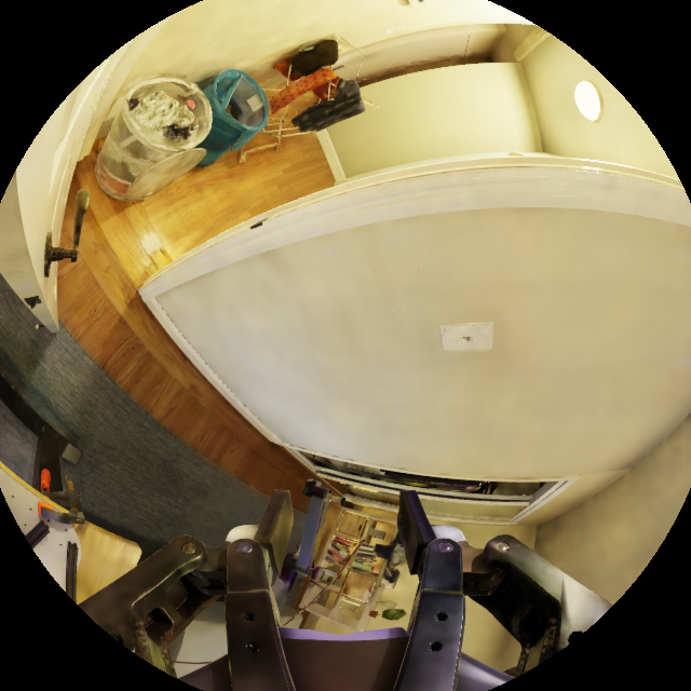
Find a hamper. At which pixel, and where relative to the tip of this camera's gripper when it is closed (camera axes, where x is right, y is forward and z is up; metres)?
[116, 170], offset (-1.006, 0.502, 0.846)

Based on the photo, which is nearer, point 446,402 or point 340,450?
point 446,402

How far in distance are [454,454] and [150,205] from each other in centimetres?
194.8

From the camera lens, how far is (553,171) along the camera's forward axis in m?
0.24

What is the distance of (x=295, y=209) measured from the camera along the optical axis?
1.562 feet

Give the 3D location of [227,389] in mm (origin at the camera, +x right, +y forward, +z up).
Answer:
(-669, 1340, -248)

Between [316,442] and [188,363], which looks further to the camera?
[316,442]

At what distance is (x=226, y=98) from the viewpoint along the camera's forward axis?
2.378 feet

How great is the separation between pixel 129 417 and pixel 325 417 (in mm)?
977

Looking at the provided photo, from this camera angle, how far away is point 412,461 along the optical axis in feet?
3.97

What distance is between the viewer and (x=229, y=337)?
36.50 inches

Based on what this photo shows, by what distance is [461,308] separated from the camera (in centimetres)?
51.1

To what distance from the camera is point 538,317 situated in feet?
1.46

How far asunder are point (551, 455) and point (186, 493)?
1.87 m

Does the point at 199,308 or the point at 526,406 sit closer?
the point at 526,406

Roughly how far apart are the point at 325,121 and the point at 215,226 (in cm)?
93.9

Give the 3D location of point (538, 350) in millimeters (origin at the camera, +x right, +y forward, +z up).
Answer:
(464, 500, -12)

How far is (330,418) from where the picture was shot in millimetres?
1124
